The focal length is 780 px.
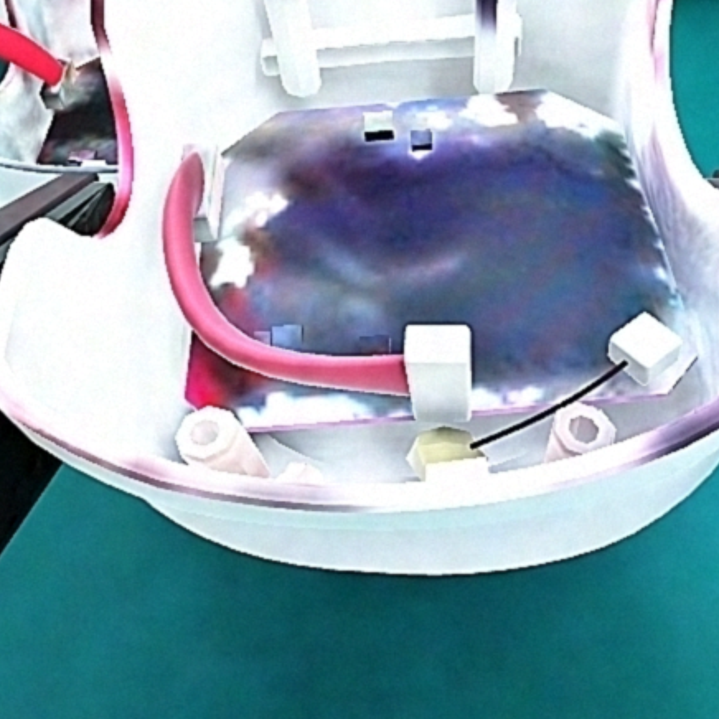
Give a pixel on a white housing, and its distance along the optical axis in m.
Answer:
(292,256), 0.094 m

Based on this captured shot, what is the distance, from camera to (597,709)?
0.418ft

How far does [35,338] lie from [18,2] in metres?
0.142

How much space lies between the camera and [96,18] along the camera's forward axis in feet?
0.275

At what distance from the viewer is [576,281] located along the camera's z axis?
8.8cm

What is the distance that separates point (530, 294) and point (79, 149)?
12.7cm

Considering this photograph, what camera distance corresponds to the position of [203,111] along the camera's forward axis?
0.113 meters

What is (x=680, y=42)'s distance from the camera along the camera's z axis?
0.676ft

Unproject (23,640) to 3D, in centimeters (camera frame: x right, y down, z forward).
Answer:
(-5.4, 4.5, 13.7)

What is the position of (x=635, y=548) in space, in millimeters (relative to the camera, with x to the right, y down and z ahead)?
(48, 32, 139)

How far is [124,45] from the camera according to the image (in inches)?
3.49

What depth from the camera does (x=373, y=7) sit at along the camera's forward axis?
0.105m

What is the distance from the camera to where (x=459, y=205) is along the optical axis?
9.6cm

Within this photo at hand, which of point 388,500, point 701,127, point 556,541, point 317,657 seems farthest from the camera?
point 701,127

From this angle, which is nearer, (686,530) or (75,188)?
(75,188)

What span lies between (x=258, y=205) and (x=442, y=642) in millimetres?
79

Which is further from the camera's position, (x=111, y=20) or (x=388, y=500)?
(x=111, y=20)

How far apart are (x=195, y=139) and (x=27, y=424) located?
0.219 ft
